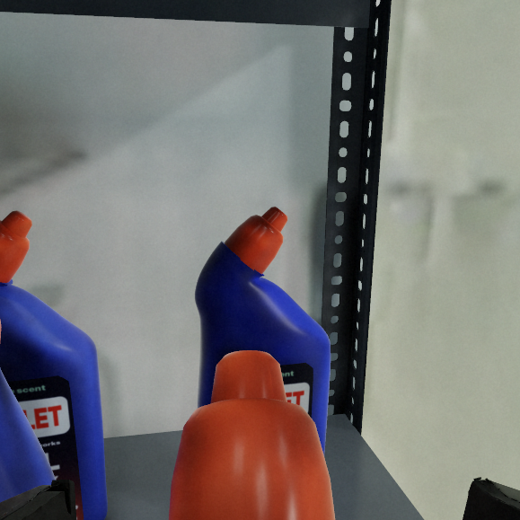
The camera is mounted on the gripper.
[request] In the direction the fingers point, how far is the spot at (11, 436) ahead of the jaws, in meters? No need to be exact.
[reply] 0.10 m
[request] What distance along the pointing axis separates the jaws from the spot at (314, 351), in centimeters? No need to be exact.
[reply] 26 cm
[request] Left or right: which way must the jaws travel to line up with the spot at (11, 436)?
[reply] left
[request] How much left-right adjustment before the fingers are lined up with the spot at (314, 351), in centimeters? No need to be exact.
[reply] 4 cm right
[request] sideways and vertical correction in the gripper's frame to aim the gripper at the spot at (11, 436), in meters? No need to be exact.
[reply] 0.09 m left, 0.05 m down
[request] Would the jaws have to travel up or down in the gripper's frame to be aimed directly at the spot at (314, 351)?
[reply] down
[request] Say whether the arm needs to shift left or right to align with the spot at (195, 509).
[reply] left
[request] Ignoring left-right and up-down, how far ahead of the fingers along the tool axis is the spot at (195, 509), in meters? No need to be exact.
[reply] 0.01 m
